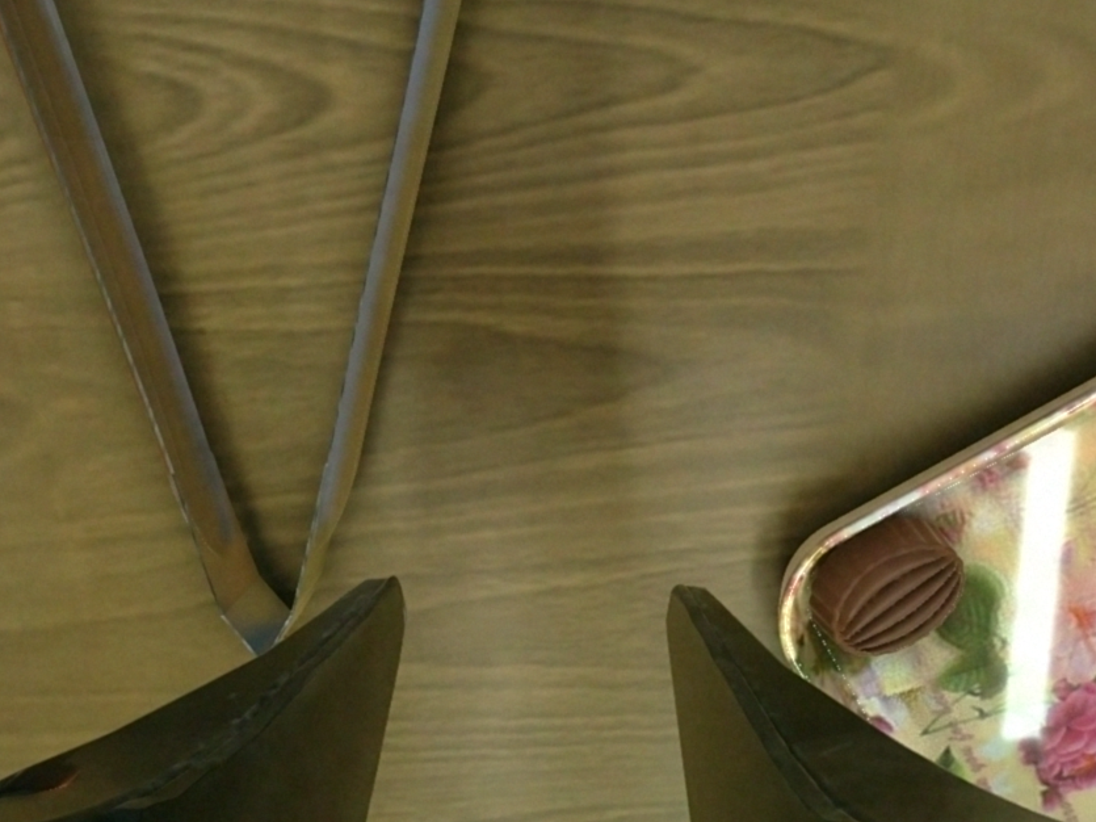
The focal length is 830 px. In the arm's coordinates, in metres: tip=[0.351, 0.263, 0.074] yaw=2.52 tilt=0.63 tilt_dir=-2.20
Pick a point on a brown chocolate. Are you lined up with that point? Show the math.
Brown chocolate: pixel (912, 579)
Where the gripper would land if lowered vertically: (546, 477)
Gap right in the image ≈ 0.085 m
Gap up in the image ≈ -0.018 m
Image right, in the arm's axes = (cos(yaw), sin(yaw)) = (cos(2.52), sin(2.52)) = (-0.813, 0.582)
Image up, in the arm's axes = (-sin(yaw), cos(yaw)) = (-0.582, -0.813)
Move = gap right · image right + gap up · image up = 0.085 · (-0.813, 0.582) + (-0.018) · (-0.582, -0.813) = (-0.059, 0.064) m
New position = tip + move = (0.351, 0.263) + (-0.059, 0.064) = (0.292, 0.327) m
Length of the move = √((-0.059)² + 0.064²) = 0.087 m
Lined up (within 0.02 m)? 0.087 ≥ 0.02, so no
